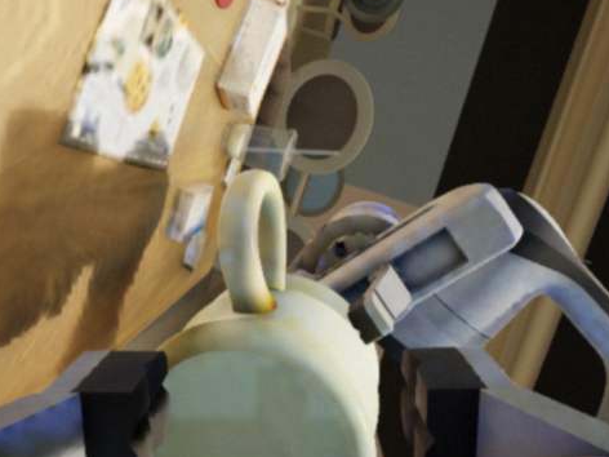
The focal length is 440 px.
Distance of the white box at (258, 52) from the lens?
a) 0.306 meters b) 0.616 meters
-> b
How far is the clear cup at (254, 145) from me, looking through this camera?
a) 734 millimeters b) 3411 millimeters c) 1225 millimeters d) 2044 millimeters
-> a
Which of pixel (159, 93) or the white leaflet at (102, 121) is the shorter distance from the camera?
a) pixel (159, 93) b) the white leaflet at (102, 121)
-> b
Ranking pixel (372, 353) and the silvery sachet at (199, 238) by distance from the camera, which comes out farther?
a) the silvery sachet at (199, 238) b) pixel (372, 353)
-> a
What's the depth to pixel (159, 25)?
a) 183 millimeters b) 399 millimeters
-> b
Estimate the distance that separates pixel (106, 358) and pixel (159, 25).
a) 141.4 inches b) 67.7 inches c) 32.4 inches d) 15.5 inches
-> d
